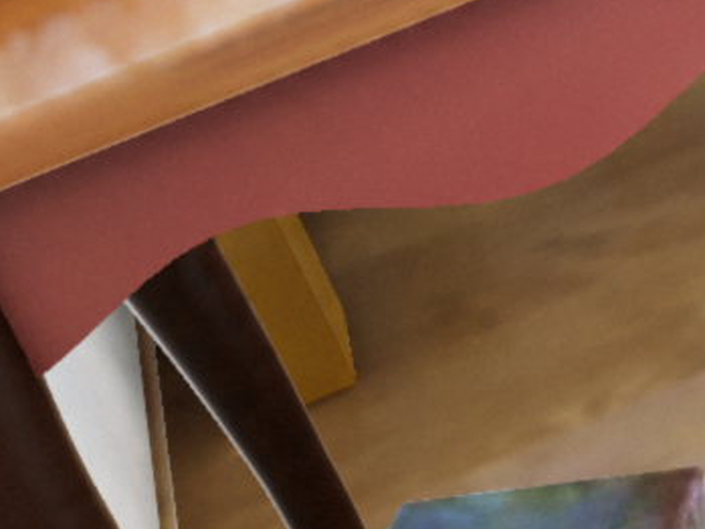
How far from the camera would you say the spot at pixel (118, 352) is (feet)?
6.0 ft

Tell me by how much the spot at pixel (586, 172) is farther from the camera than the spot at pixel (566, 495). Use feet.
1.0 ft

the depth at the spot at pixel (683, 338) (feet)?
5.7 ft

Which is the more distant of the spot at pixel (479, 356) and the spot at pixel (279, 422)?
the spot at pixel (479, 356)

